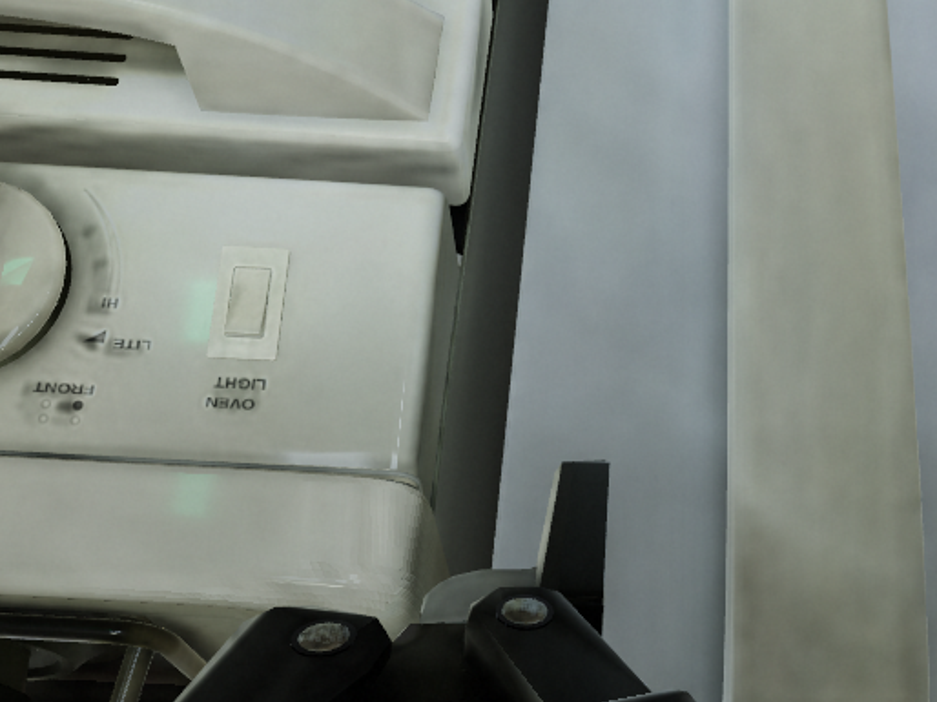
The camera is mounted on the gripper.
[INFO] L/R offset from the jaws to point column 443, row 566: left by 79 mm
[INFO] fingertips → point column 434, row 491: 186 mm
[INFO] point column 443, row 566 z distance from camera: 349 mm
